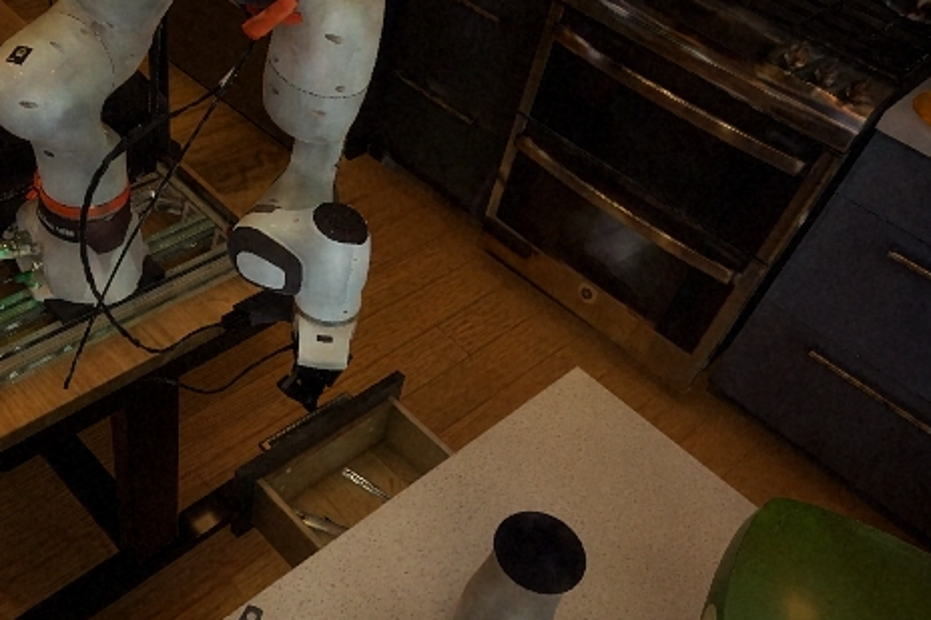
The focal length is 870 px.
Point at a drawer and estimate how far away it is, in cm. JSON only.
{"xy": [853, 424], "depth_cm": 205.9}
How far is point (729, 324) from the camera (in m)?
2.096
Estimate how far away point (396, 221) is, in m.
2.727
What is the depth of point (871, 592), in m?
0.653
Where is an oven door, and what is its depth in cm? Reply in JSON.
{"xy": [781, 163], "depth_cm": 178.3}
